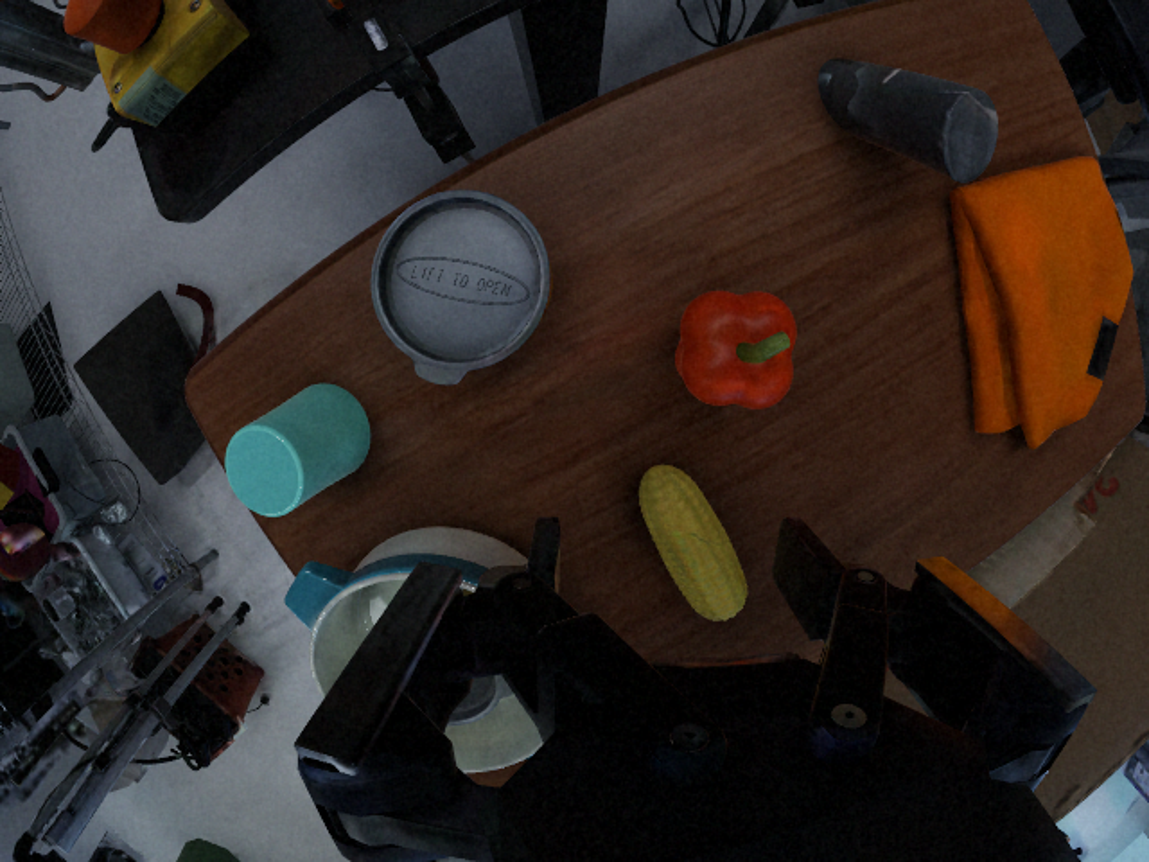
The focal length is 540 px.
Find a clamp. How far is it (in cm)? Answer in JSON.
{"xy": [394, 70], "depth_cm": 18.1}
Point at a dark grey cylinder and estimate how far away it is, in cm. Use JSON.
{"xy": [882, 117], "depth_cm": 18.0}
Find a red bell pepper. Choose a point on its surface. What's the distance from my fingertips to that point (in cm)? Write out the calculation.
Where the fingertips would meet: at (670, 537), depth ≈ 16.9 cm
Red bell pepper: at (756, 349), depth ≈ 17.6 cm
Ahead = object depth - fingertip depth = 17.6 - 16.9 = 0.7 cm
Right of the fingertips ≈ 3.2 cm
Down from the fingertips ≈ -6.2 cm
Distance = sqrt(ahead^2 + right^2 + down^2) = sqrt(0.7^2 + 3.2^2 + (-6.2)^2) = 7.0 cm
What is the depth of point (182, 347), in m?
0.92
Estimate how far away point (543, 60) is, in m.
0.44
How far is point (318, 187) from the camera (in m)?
0.90
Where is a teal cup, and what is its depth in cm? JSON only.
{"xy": [306, 437], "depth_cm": 19.7}
